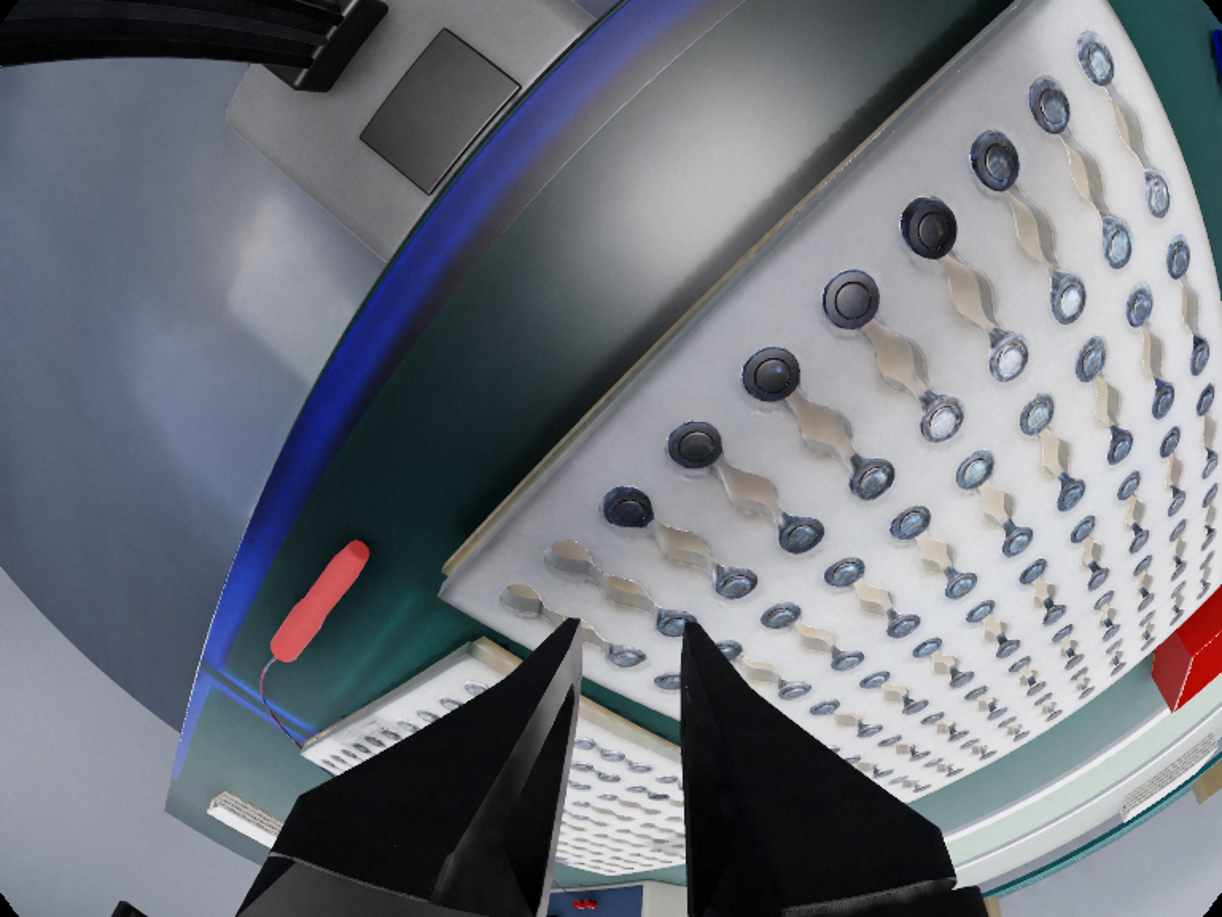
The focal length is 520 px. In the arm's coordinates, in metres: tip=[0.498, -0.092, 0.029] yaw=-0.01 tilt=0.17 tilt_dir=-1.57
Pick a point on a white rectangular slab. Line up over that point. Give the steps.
White rectangular slab: at (537, 585)
Going straight down, the gripper lands at: (635, 570)
Error right in the picture: about -0.027 m
Error up in the picture: about -0.007 m
Picture right, in the arm's axes = (cos(yaw), sin(yaw)) = (cos(-0.01), sin(-0.01)) = (1.000, -0.010)
Picture up, in the arm's axes = (-sin(yaw), cos(yaw)) = (0.010, 1.000)
Move = error right * picture right + error up * picture up = -0.027 * (1.000, -0.010) + (-0.007) * (0.010, 1.000) = (-0.027, -0.007) m
Goal = tip + move = (0.498, -0.092) + (-0.027, -0.007) = (0.471, -0.099) m
Length of the move = sqrt((-0.027)^2 + (-0.007)^2) = 0.028 m
Lined up before moving (within 0.02 m)? 0.028 >= 0.02, so no
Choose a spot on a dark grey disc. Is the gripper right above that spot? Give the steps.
Dark grey disc: at (850, 292)
Going straight down, the gripper lands at: (635, 570)
Error right in the picture: about 0.041 m
Error up in the picture: about 0.072 m
Picture right, in the arm's axes = (cos(yaw), sin(yaw)) = (cos(-0.01), sin(-0.01)) = (1.000, -0.010)
Picture up, in the arm's axes = (-sin(yaw), cos(yaw)) = (0.010, 1.000)
Move = error right * picture right + error up * picture up = 0.041 * (1.000, -0.010) + 0.072 * (0.010, 1.000) = (0.042, 0.072) m
Goal = tip + move = (0.498, -0.092) + (0.042, 0.072) = (0.540, -0.020) m
Length of the move = sqrt(0.042^2 + 0.072^2) = 0.083 m
Lined up (within 0.02 m)? 0.083 >= 0.02, so no
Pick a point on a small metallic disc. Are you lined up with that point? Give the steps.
Small metallic disc: at (1063, 288)
Going straight down, the gripper lands at: (635, 570)
Error right in the picture: about 0.098 m
Error up in the picture: about 0.081 m
Picture right, in the arm's axes = (cos(yaw), sin(yaw)) = (cos(-0.01), sin(-0.01)) = (1.000, -0.010)
Picture up, in the arm's axes = (-sin(yaw), cos(yaw)) = (0.010, 1.000)
Move = error right * picture right + error up * picture up = 0.098 * (1.000, -0.010) + 0.081 * (0.010, 1.000) = (0.099, 0.080) m
Goal = tip + move = (0.498, -0.092) + (0.099, 0.080) = (0.597, -0.012) m
Length of the move = sqrt(0.099^2 + 0.080^2) = 0.127 m
Lined up (within 0.02 m)? 0.127 >= 0.02, so no
